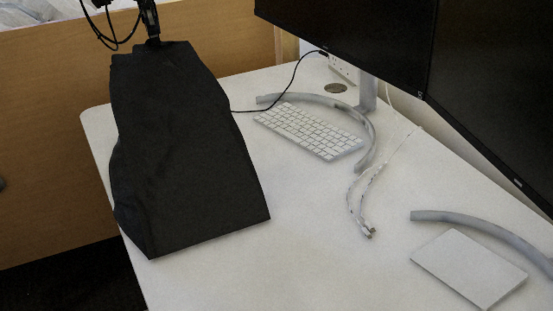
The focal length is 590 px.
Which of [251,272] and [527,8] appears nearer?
[527,8]

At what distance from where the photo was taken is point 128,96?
117.2 cm

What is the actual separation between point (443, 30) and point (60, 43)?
1.01 m

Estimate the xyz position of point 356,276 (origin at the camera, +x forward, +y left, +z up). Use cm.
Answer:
(100.9, -13.6, -20.7)

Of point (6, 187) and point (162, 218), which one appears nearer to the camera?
point (162, 218)

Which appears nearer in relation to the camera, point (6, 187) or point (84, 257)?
point (6, 187)

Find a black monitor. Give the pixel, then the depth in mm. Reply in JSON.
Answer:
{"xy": [390, 34], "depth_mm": 1152}

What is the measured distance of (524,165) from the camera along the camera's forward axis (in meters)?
0.86

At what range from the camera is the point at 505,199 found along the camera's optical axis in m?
1.17

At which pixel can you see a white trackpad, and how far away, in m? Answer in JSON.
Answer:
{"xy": [470, 281], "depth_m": 0.978}

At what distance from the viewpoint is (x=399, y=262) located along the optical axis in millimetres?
1034

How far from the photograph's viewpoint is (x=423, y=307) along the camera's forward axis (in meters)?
0.94

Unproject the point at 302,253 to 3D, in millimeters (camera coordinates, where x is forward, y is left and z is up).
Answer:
(1064, -47, -176)

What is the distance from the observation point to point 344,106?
1493 mm

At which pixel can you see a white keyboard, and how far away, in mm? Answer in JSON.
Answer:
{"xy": [329, 147], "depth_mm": 1348}

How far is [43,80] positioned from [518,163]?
4.023ft

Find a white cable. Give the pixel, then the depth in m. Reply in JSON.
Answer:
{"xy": [371, 226], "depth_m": 1.108}

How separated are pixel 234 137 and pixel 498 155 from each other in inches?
19.56

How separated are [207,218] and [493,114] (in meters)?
0.54

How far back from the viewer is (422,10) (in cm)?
106.6

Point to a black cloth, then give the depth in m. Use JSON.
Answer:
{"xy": [164, 168], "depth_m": 1.110}

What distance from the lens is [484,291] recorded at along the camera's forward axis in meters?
0.96
